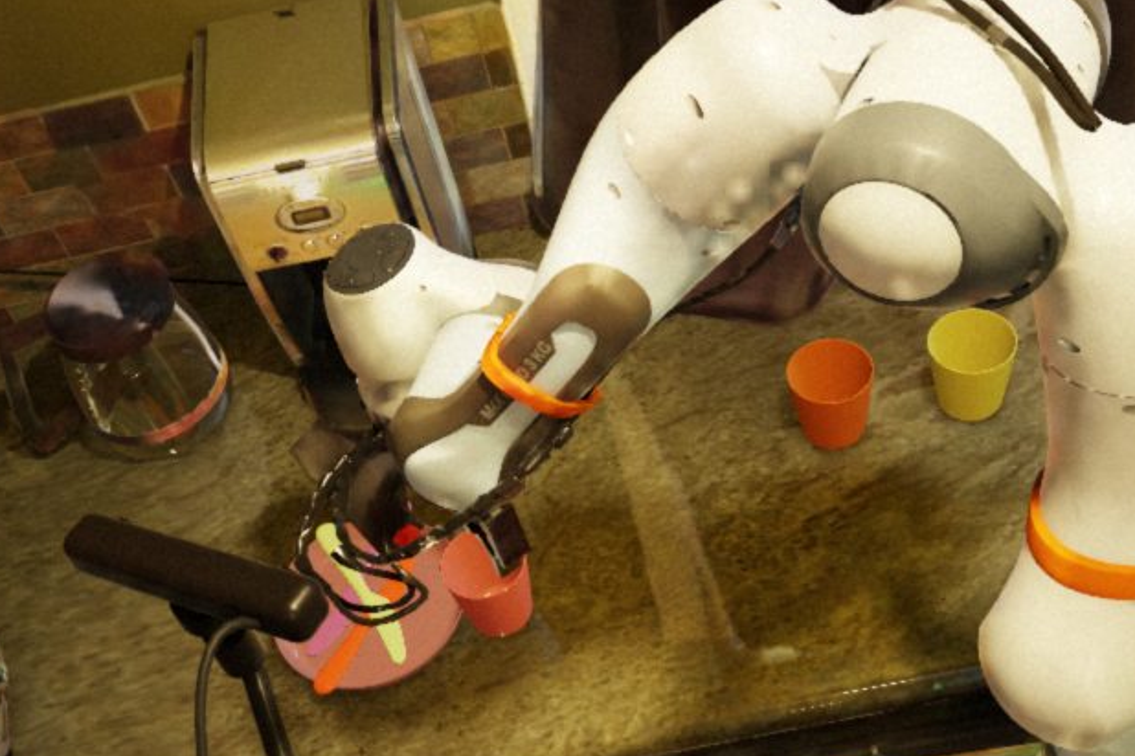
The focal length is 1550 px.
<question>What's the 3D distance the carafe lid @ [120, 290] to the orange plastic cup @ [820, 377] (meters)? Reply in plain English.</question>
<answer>The 3D distance between the carafe lid @ [120, 290] and the orange plastic cup @ [820, 377] comes to 0.68 m.</answer>
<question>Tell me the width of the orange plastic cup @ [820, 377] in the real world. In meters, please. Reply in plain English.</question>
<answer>Edge to edge, the orange plastic cup @ [820, 377] spans 0.07 m.</answer>
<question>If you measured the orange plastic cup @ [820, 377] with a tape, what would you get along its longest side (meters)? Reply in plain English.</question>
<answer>The physical length of the orange plastic cup @ [820, 377] comes to roughly 0.10 m.</answer>
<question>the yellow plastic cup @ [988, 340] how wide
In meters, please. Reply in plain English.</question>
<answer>The span of the yellow plastic cup @ [988, 340] from edge to edge is 0.07 m.</answer>
